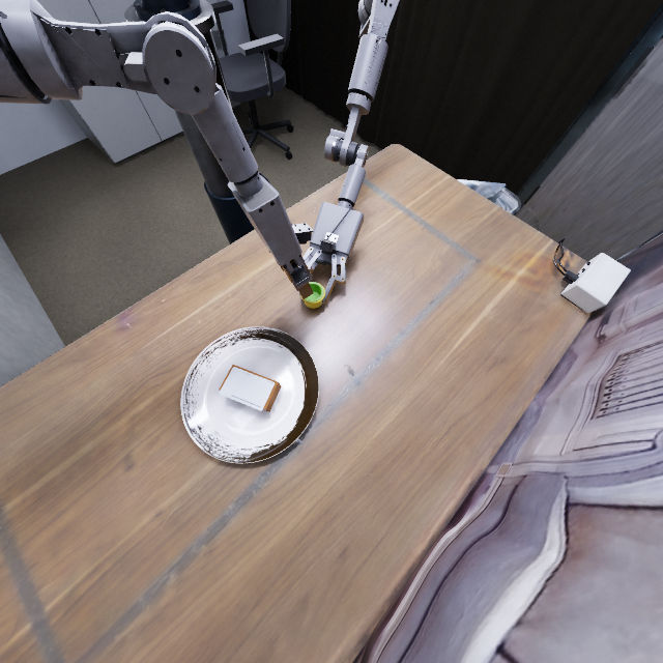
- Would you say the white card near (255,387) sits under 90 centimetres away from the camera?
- Yep
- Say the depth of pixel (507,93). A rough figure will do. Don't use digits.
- One hundred forty-two centimetres
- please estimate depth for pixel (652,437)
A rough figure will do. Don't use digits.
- Twenty-seven centimetres
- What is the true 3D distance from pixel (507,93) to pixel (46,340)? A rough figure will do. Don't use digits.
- Two hundred seventy-three centimetres
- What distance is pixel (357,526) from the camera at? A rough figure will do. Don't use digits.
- Forty-four centimetres
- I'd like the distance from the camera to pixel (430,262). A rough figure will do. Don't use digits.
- Sixty-seven centimetres
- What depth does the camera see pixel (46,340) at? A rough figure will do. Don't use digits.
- One hundred thirty-four centimetres
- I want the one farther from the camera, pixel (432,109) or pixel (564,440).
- Pixel (432,109)
